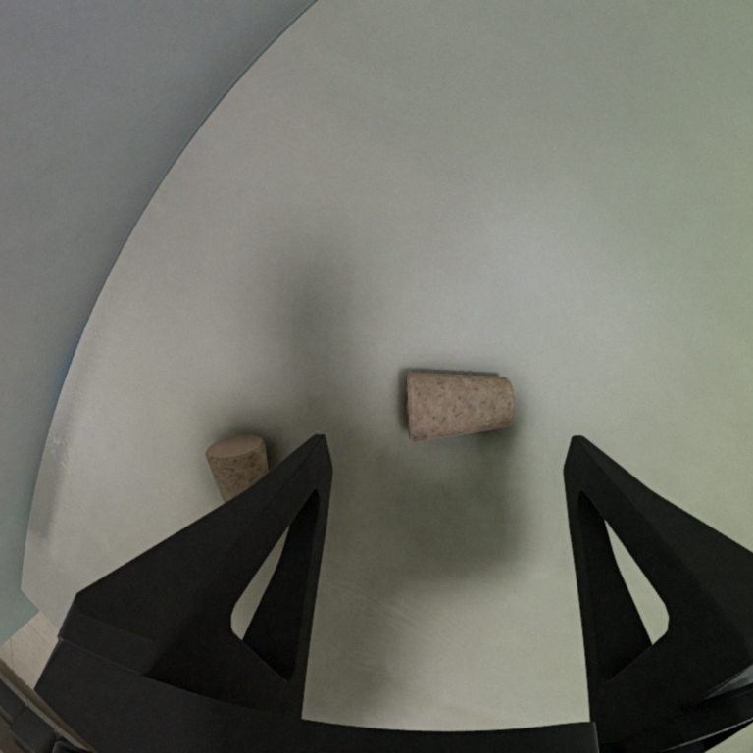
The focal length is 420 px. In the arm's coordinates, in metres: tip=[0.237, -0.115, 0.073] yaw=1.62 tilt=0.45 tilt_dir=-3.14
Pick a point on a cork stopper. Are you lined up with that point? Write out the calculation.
Cork stopper: pixel (484, 394)
Going straight down, the gripper lands at: (446, 432)
Error right in the image ≈ 0.012 m
Error up in the image ≈ 0.012 m
Image right, in the arm's axes = (cos(yaw), sin(yaw)) = (cos(1.62), sin(1.62)) = (-0.049, 0.999)
Image up, in the arm's axes = (-sin(yaw), cos(yaw)) = (-0.999, -0.049)
Move = error right * image right + error up * image up = 0.012 * (-0.049, 0.999) + 0.012 * (-0.999, -0.049) = (-0.013, 0.011) m
Target = tip + move = (0.237, -0.115) + (-0.013, 0.011) = (0.224, -0.104) m
Distance to move = sqrt((-0.013)^2 + 0.011^2) = 0.017 m
Lined up (within 0.02 m)? 0.017 < 0.02, so yes
